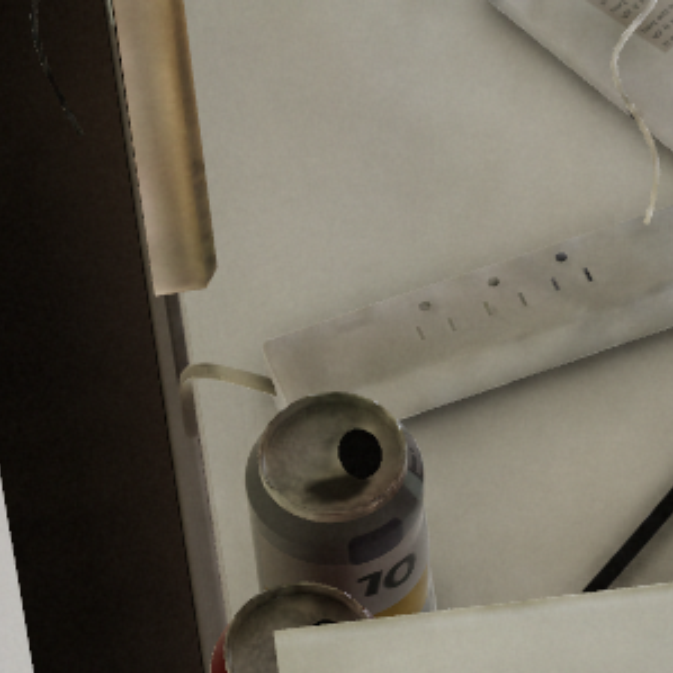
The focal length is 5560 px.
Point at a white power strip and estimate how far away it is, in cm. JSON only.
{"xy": [374, 352], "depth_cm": 215.2}
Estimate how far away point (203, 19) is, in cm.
228.4
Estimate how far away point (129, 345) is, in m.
3.115
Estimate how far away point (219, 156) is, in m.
2.245
